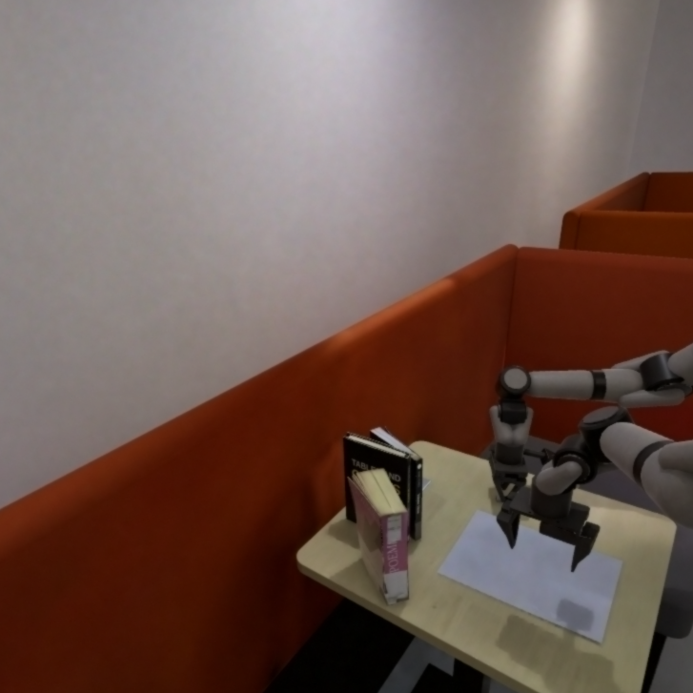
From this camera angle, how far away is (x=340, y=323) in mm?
1458

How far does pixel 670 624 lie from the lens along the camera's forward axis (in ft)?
4.31

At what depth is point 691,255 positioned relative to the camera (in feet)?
7.75

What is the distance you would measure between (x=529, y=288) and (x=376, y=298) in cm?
59.3

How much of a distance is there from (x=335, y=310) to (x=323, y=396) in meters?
0.43

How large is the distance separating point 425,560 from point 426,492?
0.713 feet

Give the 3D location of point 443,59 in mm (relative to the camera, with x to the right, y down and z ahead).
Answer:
(284, -857, 1665)

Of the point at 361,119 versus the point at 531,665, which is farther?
the point at 361,119

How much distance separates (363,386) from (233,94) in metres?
0.64

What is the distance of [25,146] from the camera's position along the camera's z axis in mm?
709

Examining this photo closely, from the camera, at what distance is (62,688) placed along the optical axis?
0.64 meters

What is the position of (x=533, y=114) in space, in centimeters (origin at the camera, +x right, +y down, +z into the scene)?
(80.2, -100.2, 243.6)

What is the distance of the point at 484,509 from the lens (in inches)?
45.93

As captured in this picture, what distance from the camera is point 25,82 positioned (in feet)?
2.29

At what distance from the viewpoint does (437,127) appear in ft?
5.61

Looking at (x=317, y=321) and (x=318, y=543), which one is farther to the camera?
(x=317, y=321)

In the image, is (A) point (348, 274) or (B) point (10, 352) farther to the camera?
(A) point (348, 274)
